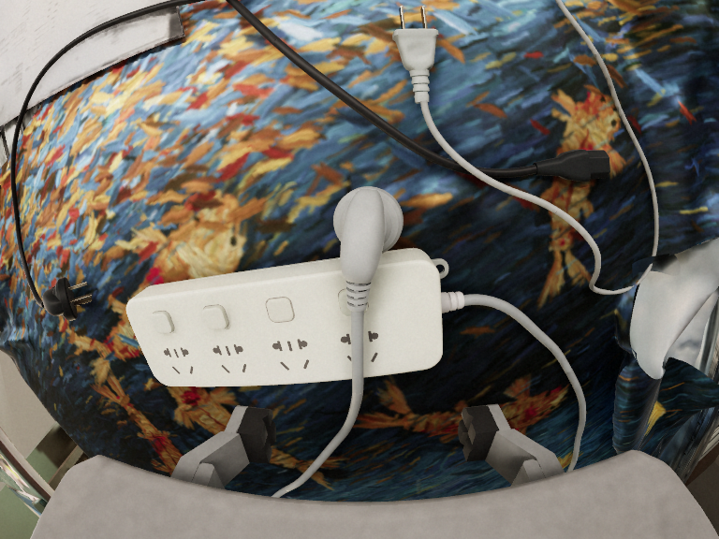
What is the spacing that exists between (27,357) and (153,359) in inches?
10.95

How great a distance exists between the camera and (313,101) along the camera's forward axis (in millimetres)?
167

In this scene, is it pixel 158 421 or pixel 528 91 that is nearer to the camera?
pixel 528 91

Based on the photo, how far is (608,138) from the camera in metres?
0.167

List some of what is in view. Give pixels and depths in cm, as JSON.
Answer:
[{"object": "grey power plug", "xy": [358, 233], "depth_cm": 14.6}, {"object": "black power cable", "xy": [313, 72], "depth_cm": 14.5}, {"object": "white power strip", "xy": [275, 337], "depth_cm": 18.4}]

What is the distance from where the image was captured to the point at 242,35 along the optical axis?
151 mm

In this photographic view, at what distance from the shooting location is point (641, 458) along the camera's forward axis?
0.210ft

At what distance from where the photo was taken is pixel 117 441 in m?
0.273

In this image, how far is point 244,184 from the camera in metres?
0.183

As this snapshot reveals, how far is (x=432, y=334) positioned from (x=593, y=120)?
0.183 meters

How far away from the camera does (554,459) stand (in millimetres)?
82

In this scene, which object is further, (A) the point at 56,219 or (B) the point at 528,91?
(A) the point at 56,219

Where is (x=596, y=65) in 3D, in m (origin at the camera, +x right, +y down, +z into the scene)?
(0.165, -0.142, 0.150)

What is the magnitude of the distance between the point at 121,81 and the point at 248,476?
1.221 feet

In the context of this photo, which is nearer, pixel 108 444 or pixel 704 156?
pixel 704 156

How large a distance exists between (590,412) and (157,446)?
0.462 m

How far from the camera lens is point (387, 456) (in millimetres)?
259

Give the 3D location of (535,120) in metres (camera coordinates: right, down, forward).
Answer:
(0.111, -0.094, 0.167)
